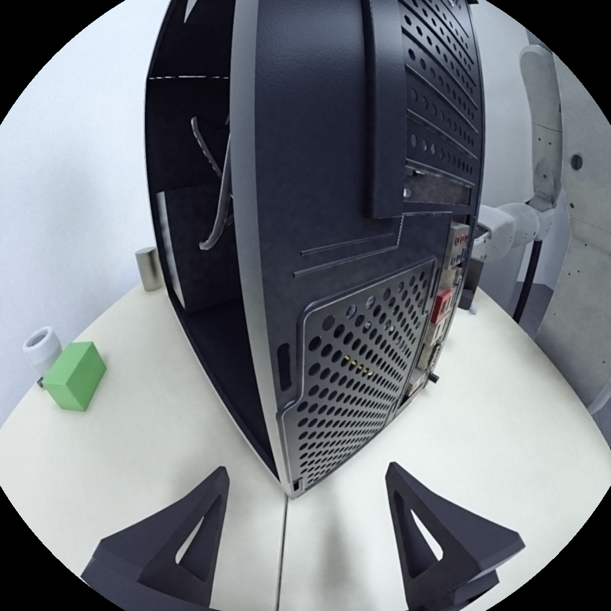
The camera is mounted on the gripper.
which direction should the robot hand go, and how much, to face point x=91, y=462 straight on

left: 20.8 centimetres, down: 7.3 centimetres

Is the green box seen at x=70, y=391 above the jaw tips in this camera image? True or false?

true

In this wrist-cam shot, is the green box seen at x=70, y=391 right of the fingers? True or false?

false

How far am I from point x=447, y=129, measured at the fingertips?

about 18.2 centimetres

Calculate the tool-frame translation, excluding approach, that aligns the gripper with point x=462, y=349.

right: 22.0 centimetres, down: 2.2 centimetres

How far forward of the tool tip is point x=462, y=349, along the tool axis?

about 19.1 centimetres

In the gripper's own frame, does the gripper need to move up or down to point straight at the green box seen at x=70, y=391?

down

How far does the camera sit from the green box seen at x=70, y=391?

about 16.6 centimetres

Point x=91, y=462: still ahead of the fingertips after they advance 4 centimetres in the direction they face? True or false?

false

